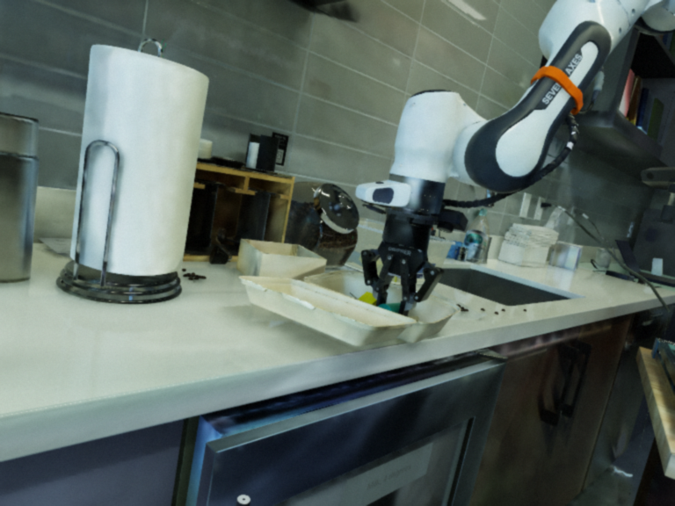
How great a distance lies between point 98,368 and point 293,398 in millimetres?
221

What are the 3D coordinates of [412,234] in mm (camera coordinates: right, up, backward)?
(112, 27, -704)

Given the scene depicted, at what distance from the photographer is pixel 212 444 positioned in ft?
1.469

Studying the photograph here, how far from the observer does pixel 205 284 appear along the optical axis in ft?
2.626

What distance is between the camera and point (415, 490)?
2.482 feet

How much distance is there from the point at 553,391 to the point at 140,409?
1161 mm

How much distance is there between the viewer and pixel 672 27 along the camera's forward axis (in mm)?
734

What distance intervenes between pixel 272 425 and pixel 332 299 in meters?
0.250

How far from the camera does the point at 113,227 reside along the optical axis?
2.002 ft

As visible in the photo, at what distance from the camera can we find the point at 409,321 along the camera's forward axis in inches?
25.67

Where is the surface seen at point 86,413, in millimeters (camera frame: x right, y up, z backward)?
(-207, -132, -390)

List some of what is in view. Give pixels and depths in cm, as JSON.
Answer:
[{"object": "metal paper towel holder", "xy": [79, 271], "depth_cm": 64.8}, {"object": "silver lid", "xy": [334, 199], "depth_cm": 109.0}, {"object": "takeout clamshell container", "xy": [341, 309], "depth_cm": 70.1}, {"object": "white paper towel roll", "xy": [156, 216], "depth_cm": 62.9}]

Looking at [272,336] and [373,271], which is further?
[373,271]

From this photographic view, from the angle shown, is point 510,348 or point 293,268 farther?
point 510,348

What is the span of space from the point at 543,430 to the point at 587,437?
509 millimetres

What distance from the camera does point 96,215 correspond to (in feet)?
2.002

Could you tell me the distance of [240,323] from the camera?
0.640 metres

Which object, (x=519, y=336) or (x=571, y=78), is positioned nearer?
(x=571, y=78)
